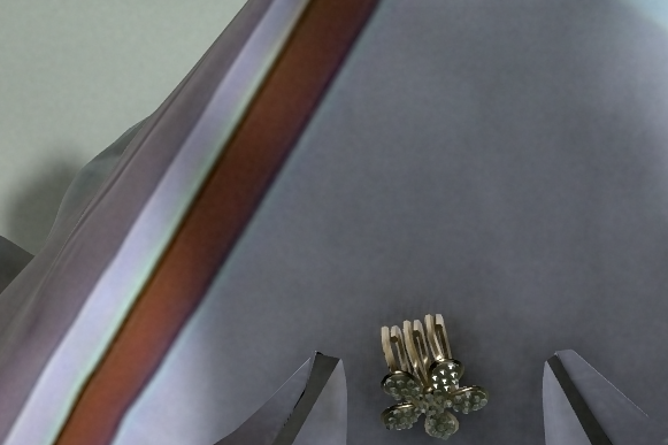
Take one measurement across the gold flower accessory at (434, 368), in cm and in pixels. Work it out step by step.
True span ≈ 2.2 cm
Opposite edges: (434, 316), (434, 436)
Span in pixels = 436 - 316 = 120 px
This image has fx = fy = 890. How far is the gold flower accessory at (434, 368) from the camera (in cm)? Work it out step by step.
Depth = focal length * true span / span in pixels = 890 * 2.2 / 120 = 16.3 cm
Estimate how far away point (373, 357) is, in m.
0.164
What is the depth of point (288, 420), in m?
0.115
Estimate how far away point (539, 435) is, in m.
0.171
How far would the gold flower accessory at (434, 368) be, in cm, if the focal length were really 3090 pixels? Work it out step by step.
Depth = focal length * true span / span in pixels = 3090 * 2.2 / 120 = 56.7 cm
